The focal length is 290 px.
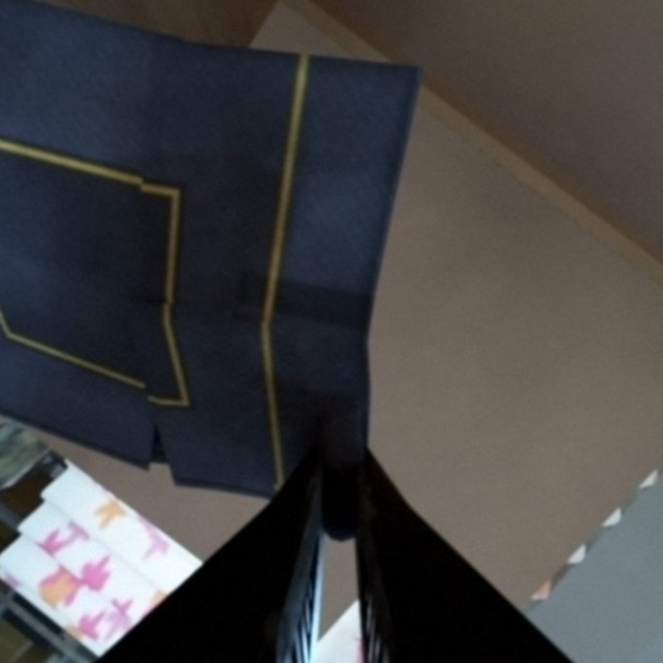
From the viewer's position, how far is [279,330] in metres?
0.087

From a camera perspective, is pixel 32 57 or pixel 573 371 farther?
pixel 573 371

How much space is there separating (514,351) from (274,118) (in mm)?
427

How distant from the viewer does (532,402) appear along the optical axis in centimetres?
39.7

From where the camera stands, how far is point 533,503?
15.55 inches

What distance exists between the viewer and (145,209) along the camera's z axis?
0.093 metres

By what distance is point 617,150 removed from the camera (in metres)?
0.314

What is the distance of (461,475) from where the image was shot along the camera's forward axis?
1.328 ft

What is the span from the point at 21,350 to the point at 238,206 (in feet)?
0.331

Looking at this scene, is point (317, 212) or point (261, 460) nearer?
point (317, 212)

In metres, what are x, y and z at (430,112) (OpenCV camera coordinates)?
(0.135, -0.284, 0.413)

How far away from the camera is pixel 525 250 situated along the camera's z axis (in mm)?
401

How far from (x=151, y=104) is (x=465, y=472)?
1.593 ft

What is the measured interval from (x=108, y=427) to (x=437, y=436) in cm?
39.9

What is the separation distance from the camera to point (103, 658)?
0.027 meters

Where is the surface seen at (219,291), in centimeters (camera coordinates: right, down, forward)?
(-3.4, -1.1, 9.1)

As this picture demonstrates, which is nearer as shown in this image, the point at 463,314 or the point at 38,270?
the point at 38,270
